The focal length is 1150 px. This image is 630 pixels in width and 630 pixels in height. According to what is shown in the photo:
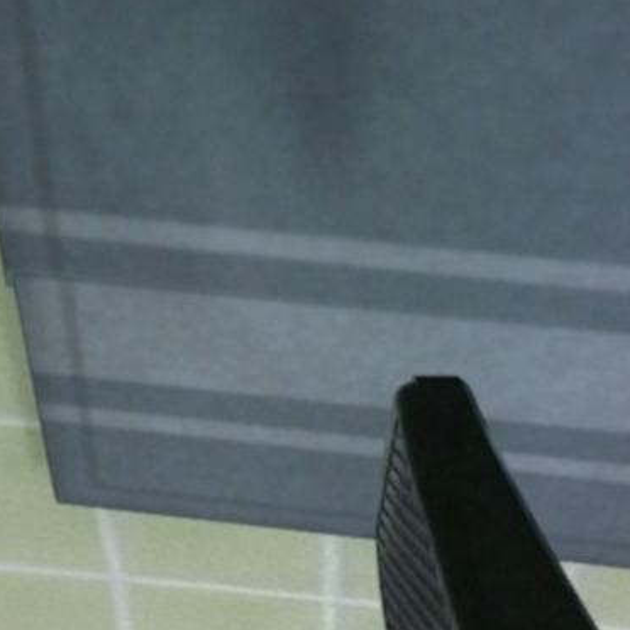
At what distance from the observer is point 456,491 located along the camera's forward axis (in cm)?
9.2

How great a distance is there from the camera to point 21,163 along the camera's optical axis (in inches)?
5.07

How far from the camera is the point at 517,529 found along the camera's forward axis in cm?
9.0

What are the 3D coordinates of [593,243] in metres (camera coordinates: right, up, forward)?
(0.031, 0.008, 0.132)

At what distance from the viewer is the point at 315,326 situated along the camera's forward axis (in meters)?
0.15

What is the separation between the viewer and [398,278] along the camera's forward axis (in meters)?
0.14

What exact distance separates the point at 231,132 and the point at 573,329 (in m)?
0.05

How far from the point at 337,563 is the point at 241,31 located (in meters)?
0.12

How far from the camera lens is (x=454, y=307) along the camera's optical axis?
142 mm

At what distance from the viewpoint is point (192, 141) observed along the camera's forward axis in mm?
125

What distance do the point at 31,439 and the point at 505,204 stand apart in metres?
0.09

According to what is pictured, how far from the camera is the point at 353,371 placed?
6.02 inches

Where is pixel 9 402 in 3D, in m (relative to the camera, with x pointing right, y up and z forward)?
(-0.047, -0.013, 0.175)

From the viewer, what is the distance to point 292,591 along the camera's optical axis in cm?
21.3

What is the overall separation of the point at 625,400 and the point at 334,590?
78mm

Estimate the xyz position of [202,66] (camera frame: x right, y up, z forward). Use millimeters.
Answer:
(-12, 26, 117)
